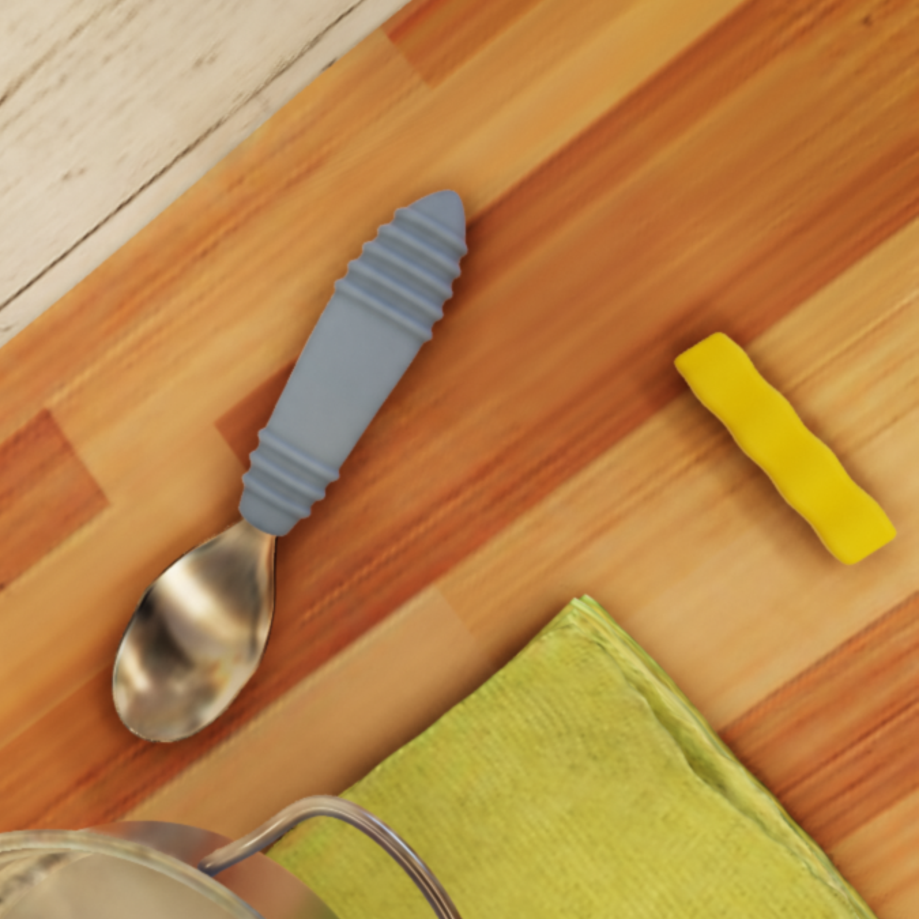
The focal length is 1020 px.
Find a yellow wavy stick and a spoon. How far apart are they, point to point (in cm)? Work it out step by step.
Yellow wavy stick: at (780, 458), depth ≈ 20.0 cm
Spoon: at (208, 598), depth ≈ 22.9 cm
Difference in the image plane ≈ 12.2 cm
Depth difference = 22.9 - 20.0 = 2.9 cm
Distance = sqrt(difference in the image plane^2 + depth difference^2) = sqrt(12.2^2 + 2.9^2) = 12.5 cm
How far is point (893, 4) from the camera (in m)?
0.21
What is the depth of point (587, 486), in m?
0.22
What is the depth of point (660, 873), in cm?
20.0
